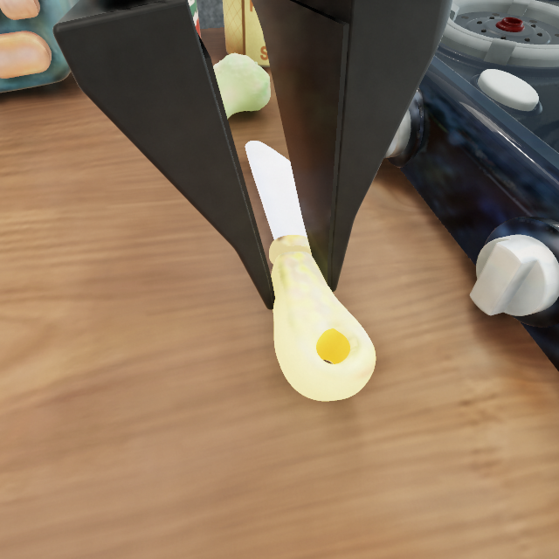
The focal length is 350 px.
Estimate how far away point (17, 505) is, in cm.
9.3
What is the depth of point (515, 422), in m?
0.106
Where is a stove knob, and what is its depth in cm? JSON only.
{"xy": [536, 279], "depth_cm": 10.7}
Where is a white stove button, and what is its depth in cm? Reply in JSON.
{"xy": [507, 88], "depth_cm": 13.9}
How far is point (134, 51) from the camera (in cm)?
5.4
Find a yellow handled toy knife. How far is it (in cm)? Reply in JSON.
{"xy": [336, 341], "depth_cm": 9.6}
